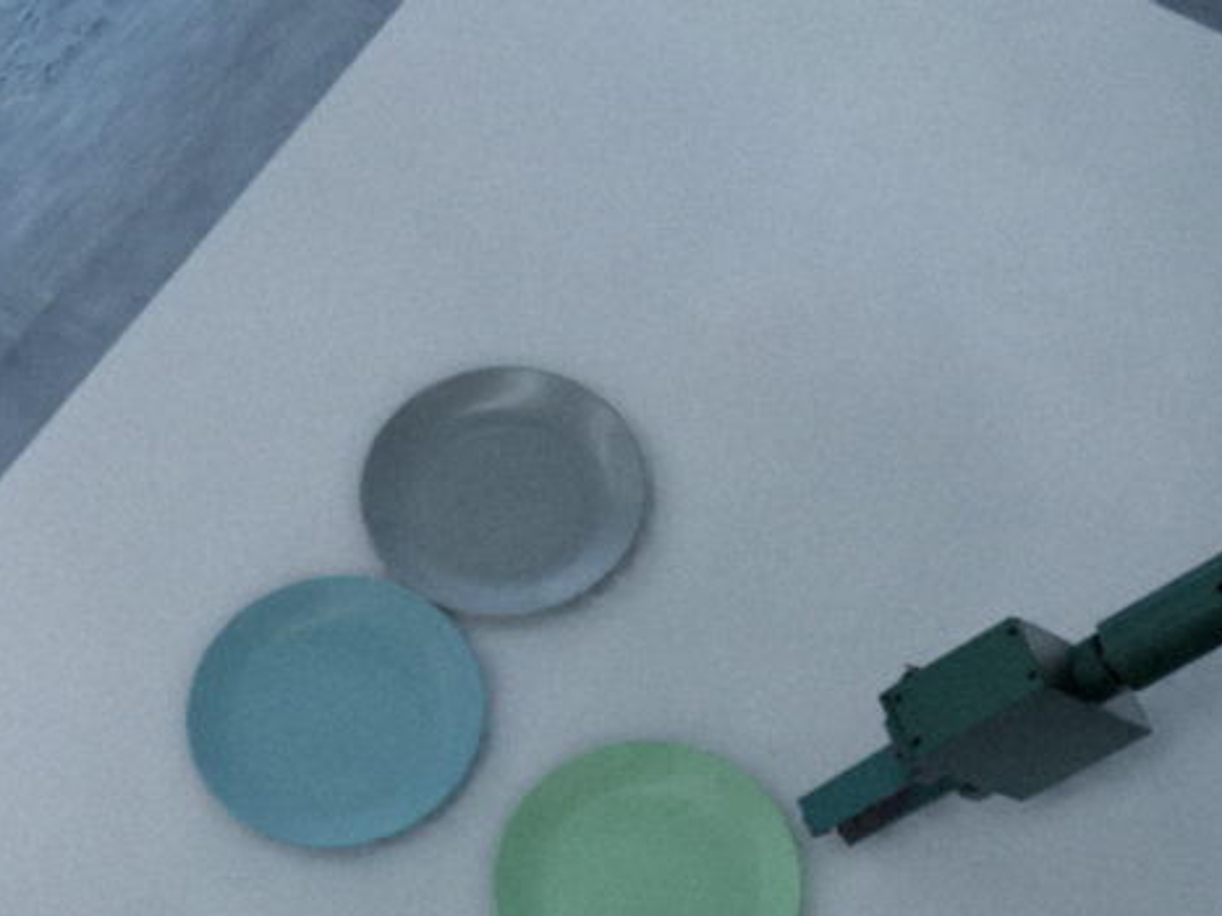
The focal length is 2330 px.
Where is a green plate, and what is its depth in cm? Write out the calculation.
Position in the image: (715, 878)
Edges: (492, 887), (802, 887)
Size in pixels = 802 − 492 = 310 px
Real size ≈ 18.2 cm
Depth = focal length × real size / size in pixels = 2330 × 18.2 / 310 = 136.8 cm
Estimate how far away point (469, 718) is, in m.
1.419
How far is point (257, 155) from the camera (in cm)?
255.4
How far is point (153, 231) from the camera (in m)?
2.519
